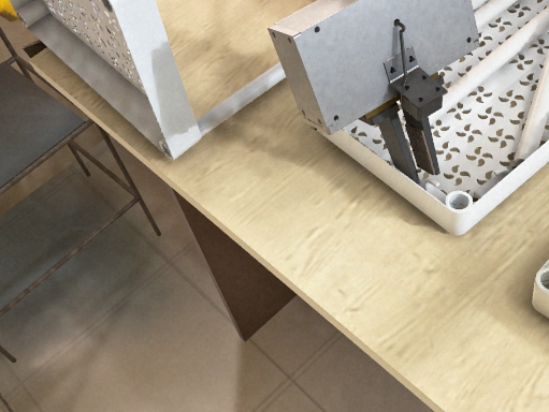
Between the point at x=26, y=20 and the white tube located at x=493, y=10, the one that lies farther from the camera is the point at x=26, y=20.
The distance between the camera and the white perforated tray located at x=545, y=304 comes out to 53.3 cm.
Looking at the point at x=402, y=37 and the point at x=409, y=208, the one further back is the point at x=409, y=208.
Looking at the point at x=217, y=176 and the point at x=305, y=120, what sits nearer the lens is the point at x=305, y=120.
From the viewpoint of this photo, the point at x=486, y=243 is 59.5 cm away.
